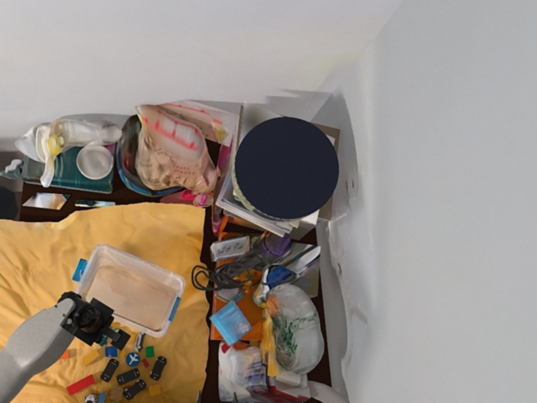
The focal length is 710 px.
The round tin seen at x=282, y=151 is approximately 0.3 m in width.
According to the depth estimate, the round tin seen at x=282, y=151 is 1.7 m from the camera.
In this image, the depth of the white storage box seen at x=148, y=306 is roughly 2.0 m.
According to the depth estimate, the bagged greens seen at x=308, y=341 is 1.9 m from the camera.
